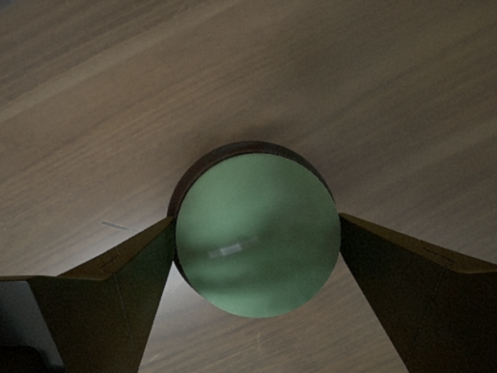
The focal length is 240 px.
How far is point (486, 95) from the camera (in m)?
0.180
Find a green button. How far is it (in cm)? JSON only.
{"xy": [234, 211], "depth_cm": 9.0}
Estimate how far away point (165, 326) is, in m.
0.186
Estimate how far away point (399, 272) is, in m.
0.073
